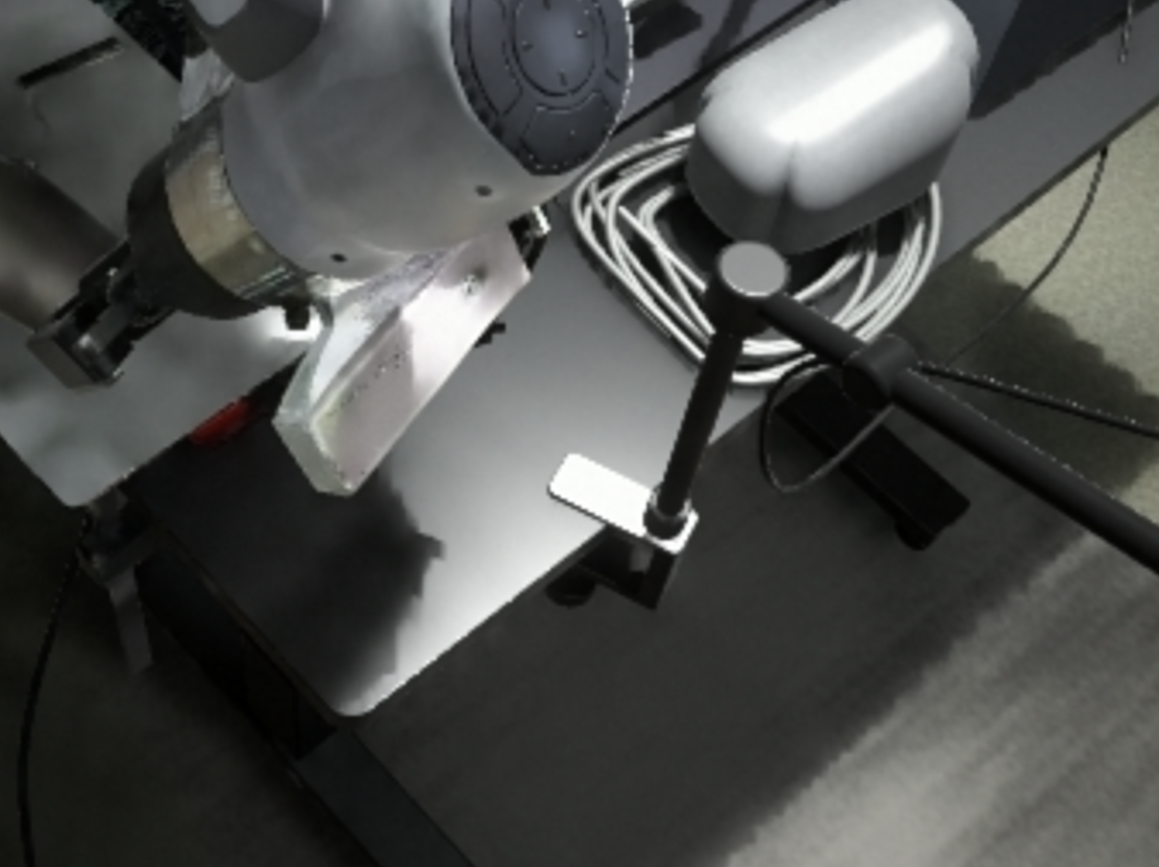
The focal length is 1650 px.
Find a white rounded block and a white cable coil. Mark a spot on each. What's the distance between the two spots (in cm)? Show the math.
White rounded block: at (895, 56), depth ≈ 88.8 cm
White cable coil: at (627, 180), depth ≈ 95.6 cm
Offset in the image plane ≈ 15.1 cm
Depth offset = 95.6 − 88.8 = 6.8 cm
Straight-line distance = √(offset in the image plane² + depth offset²) = √(15.1² + 6.8²) = 16.6 cm
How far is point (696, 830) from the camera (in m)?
1.720
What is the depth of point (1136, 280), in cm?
219.0
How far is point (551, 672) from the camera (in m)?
1.797
